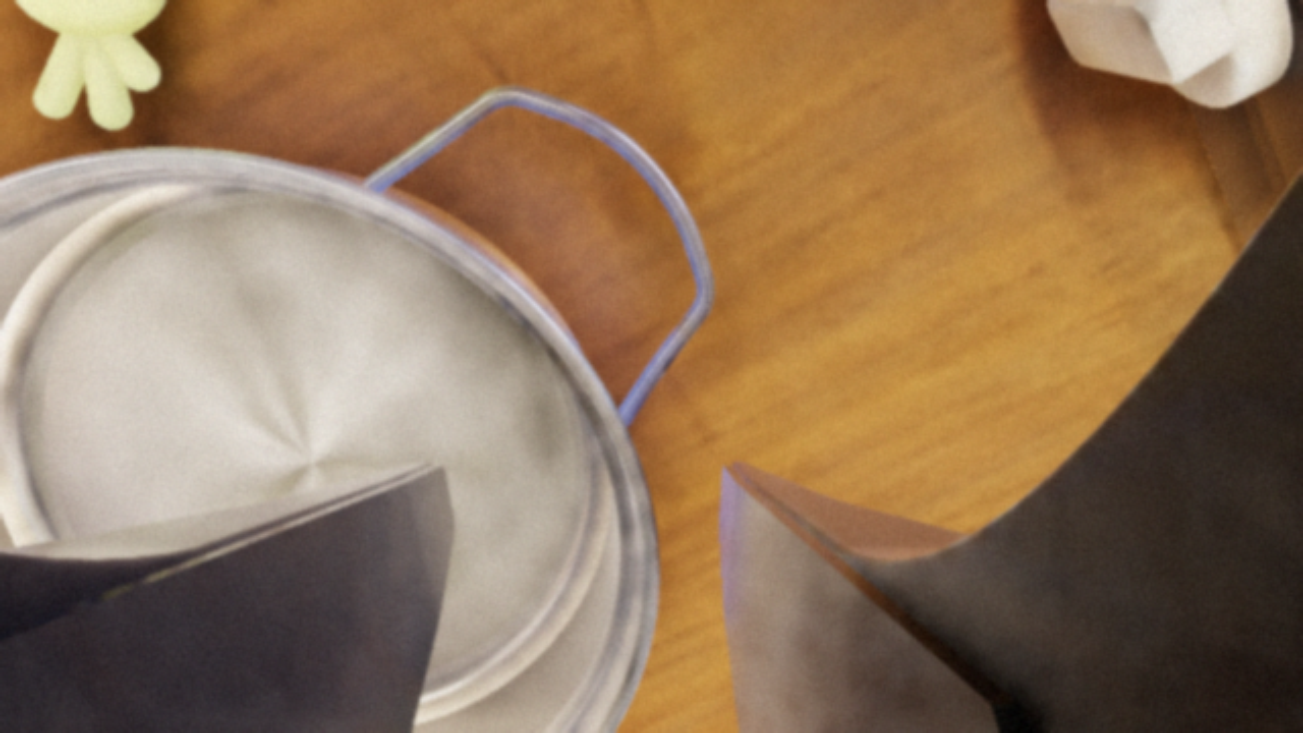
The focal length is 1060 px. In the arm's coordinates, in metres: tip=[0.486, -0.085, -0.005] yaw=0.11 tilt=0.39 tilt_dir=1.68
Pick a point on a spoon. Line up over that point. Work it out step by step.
Spoon: at (104, 39)
Spot straight below the gripper: (594, 420)
Gap right in the picture ≈ -0.057 m
Gap up in the picture ≈ 0.051 m
Picture right, in the arm's axes = (cos(yaw), sin(yaw)) = (cos(0.11), sin(0.11)) = (0.994, 0.110)
Picture up, in the arm's axes = (-sin(yaw), cos(yaw)) = (-0.110, 0.994)
Move = gap right · picture right + gap up · picture up = -0.057 · (0.994, 0.110) + 0.051 · (-0.110, 0.994) = (-0.062, 0.044) m
Target = tip + move = (0.486, -0.085) + (-0.062, 0.044) = (0.424, -0.041) m
Length of the move = √((-0.062)² + 0.044²) = 0.076 m
Already lined up (within 0.02 m)? 0.076 ≥ 0.02, so no
